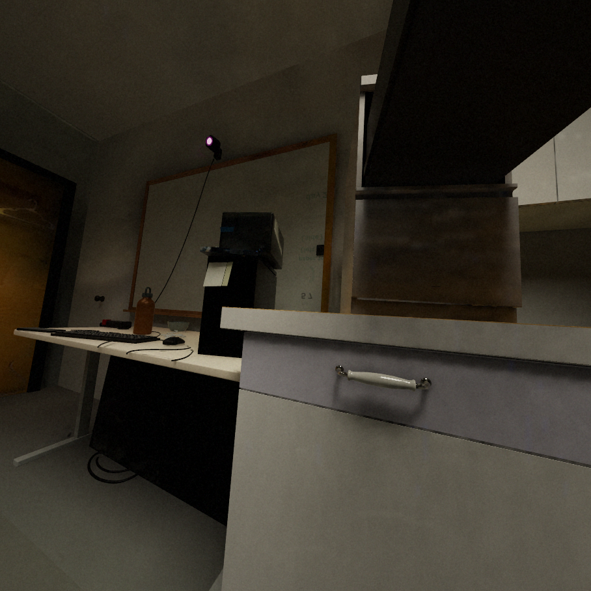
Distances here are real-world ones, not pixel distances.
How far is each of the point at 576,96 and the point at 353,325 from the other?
503mm

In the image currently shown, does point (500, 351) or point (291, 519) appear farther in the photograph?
point (291, 519)

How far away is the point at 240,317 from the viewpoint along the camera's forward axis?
0.442 metres

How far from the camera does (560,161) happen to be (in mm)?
819

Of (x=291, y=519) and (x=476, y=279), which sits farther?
(x=476, y=279)

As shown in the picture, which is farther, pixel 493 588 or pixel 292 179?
pixel 292 179

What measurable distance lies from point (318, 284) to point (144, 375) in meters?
1.186

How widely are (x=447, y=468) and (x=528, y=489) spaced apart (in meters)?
0.085

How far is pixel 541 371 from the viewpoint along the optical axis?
28.8 centimetres

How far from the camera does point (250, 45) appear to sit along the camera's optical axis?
5.087 ft

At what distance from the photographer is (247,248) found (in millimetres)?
838

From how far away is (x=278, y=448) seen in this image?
1.295 ft

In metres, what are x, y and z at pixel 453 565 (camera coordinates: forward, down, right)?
(0.295, 0.360, 0.207)

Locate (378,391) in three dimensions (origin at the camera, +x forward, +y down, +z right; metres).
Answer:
(0.350, 0.153, 0.128)

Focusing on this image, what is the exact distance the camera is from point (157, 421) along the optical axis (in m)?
1.163

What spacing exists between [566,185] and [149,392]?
2106mm

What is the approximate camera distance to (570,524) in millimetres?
264
